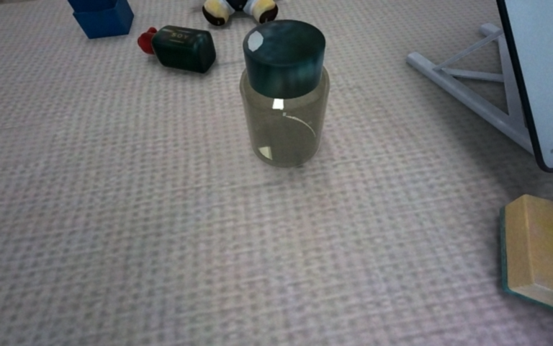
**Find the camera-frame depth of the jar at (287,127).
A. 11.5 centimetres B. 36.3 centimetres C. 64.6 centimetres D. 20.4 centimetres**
D.

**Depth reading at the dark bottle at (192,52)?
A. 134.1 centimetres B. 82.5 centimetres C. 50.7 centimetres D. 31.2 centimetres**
D.

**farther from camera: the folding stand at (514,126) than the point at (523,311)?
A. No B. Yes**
B.

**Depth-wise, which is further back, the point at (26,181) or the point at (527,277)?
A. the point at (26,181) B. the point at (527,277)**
A.

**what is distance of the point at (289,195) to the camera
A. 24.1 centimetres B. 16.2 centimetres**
A.

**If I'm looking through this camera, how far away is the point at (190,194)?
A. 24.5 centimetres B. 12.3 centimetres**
A.

